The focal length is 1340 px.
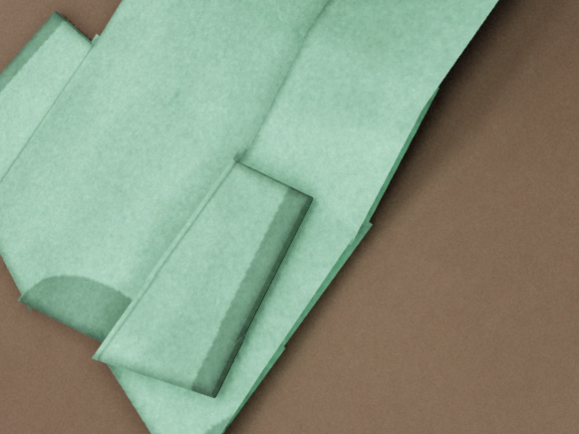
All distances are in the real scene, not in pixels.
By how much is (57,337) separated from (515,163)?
26.6cm

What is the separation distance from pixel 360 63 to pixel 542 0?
88 mm

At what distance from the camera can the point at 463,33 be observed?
0.608 metres

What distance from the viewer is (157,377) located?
0.644 metres

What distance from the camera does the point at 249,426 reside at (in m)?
0.619

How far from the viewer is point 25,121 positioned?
2.604ft

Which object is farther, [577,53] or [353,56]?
[353,56]

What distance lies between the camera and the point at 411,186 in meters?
0.622

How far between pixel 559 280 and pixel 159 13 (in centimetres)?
30.4

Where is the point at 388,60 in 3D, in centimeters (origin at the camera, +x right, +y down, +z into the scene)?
(4.6, -7.3, 62.6)

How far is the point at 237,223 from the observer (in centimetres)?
65.4

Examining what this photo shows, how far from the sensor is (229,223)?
2.155ft

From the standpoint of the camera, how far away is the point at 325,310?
0.622 meters

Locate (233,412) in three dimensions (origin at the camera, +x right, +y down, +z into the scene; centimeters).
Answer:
(-2.6, 8.9, 61.8)

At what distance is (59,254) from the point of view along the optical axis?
2.396 feet

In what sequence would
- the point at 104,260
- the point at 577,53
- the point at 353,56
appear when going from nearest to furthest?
the point at 577,53, the point at 353,56, the point at 104,260

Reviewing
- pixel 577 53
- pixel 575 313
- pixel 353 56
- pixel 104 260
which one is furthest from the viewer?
pixel 104 260

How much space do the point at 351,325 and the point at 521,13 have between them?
0.165 meters

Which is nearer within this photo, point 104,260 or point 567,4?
point 567,4

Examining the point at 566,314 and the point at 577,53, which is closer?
the point at 566,314

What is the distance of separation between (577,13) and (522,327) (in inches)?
5.84

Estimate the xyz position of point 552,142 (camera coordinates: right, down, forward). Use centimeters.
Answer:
(11.3, -3.2, 58.9)

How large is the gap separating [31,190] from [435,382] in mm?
296
